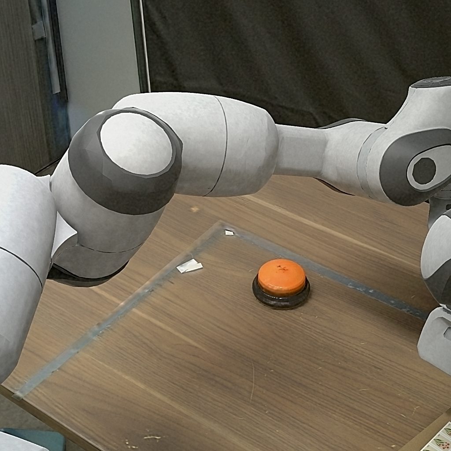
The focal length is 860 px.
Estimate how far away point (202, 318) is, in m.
1.27
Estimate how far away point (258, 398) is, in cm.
114.9
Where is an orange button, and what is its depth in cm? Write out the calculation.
Location: (272, 292)
Endpoints: (253, 280), (310, 287)
Size in the image = √((310 − 253)² + (287 − 280)²) = 57 px
Actual size ≈ 8.8 cm
Distance from the camera = focal length × actual size ÷ size in the image = 860 × 8.8 ÷ 57 = 132.8 cm
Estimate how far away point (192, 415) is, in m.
1.12
